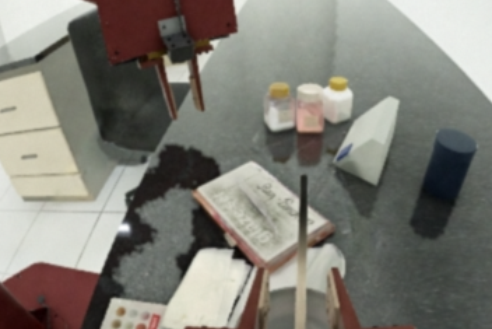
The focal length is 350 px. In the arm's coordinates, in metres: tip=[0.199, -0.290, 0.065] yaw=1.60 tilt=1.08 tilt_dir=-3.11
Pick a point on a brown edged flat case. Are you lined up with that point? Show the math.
Brown edged flat case: at (260, 235)
Spot straight below the gripper: (297, 315)
Error right in the picture ≈ -0.037 m
Error up in the picture ≈ 0.132 m
Picture right, in the arm's axes = (cos(yaw), sin(yaw)) = (cos(1.60), sin(1.60)) = (-0.029, 1.000)
Picture up, in the arm's axes = (-sin(yaw), cos(yaw)) = (-1.000, -0.029)
Move = error right × picture right + error up × picture up = -0.037 × (-0.029, 1.000) + 0.132 × (-1.000, -0.029) = (-0.131, -0.041) m
Goal = tip + move = (0.199, -0.290) + (-0.131, -0.041) = (0.068, -0.331) m
Distance to move = √((-0.131)² + (-0.041)²) = 0.137 m
Lined up (within 0.02 m)? 0.137 ≥ 0.02, so no
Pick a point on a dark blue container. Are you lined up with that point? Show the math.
Dark blue container: at (442, 178)
Spot straight below the gripper: (297, 315)
Error right in the picture ≈ 0.176 m
Error up in the picture ≈ 0.203 m
Picture right, in the arm's axes = (cos(yaw), sin(yaw)) = (cos(1.60), sin(1.60)) = (-0.029, 1.000)
Picture up, in the arm's axes = (-sin(yaw), cos(yaw)) = (-1.000, -0.029)
Move = error right × picture right + error up × picture up = 0.176 × (-0.029, 1.000) + 0.203 × (-1.000, -0.029) = (-0.208, 0.170) m
Goal = tip + move = (0.199, -0.290) + (-0.208, 0.170) = (-0.009, -0.120) m
Distance to move = √((-0.208)² + 0.170²) = 0.269 m
Lined up (within 0.02 m)? 0.269 ≥ 0.02, so no
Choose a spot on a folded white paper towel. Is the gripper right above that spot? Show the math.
Folded white paper towel: at (211, 308)
Spot straight below the gripper: (297, 315)
Error right in the picture ≈ -0.076 m
Error up in the picture ≈ 0.044 m
Picture right, in the arm's axes = (cos(yaw), sin(yaw)) = (cos(1.60), sin(1.60)) = (-0.029, 1.000)
Picture up, in the arm's axes = (-sin(yaw), cos(yaw)) = (-1.000, -0.029)
Move = error right × picture right + error up × picture up = -0.076 × (-0.029, 1.000) + 0.044 × (-1.000, -0.029) = (-0.042, -0.077) m
Goal = tip + move = (0.199, -0.290) + (-0.042, -0.077) = (0.157, -0.367) m
Distance to move = √((-0.042)² + (-0.077)²) = 0.088 m
Lined up (within 0.02 m)? 0.088 ≥ 0.02, so no
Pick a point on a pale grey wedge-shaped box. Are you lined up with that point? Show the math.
Pale grey wedge-shaped box: at (372, 128)
Spot straight below the gripper: (297, 315)
Error right in the picture ≈ 0.097 m
Error up in the picture ≈ 0.272 m
Picture right, in the arm's axes = (cos(yaw), sin(yaw)) = (cos(1.60), sin(1.60)) = (-0.029, 1.000)
Picture up, in the arm's axes = (-sin(yaw), cos(yaw)) = (-1.000, -0.029)
Move = error right × picture right + error up × picture up = 0.097 × (-0.029, 1.000) + 0.272 × (-1.000, -0.029) = (-0.275, 0.089) m
Goal = tip + move = (0.199, -0.290) + (-0.275, 0.089) = (-0.076, -0.201) m
Distance to move = √((-0.275)² + 0.089²) = 0.289 m
Lined up (within 0.02 m)? 0.289 ≥ 0.02, so no
